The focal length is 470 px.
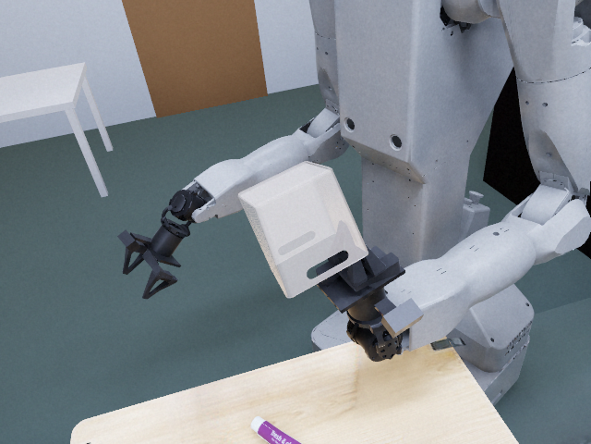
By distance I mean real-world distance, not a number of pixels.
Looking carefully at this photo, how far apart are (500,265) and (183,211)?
0.64 m

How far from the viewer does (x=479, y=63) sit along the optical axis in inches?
34.89

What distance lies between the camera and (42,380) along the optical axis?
1.78m

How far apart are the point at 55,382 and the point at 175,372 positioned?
18.12 inches

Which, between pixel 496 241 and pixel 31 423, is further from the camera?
pixel 31 423

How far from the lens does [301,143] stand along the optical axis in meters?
1.16

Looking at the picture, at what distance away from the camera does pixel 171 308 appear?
201.7 cm

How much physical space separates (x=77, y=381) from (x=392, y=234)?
1.36 metres

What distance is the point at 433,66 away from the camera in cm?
79.6

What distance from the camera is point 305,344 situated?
70.54 inches

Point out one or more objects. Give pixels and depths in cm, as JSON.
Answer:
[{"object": "plastic box", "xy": [307, 201], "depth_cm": 51.2}]

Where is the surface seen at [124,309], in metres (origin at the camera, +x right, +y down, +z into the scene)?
(-0.745, 0.380, 2.041)

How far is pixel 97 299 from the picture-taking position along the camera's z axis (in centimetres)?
211.0

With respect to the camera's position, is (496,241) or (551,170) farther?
(551,170)

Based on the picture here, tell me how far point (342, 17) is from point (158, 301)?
5.169 feet

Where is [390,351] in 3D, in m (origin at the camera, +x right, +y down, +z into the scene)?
(0.136, 0.185, 0.674)

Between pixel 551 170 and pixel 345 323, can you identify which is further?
pixel 345 323

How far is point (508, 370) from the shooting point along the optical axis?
1376 mm
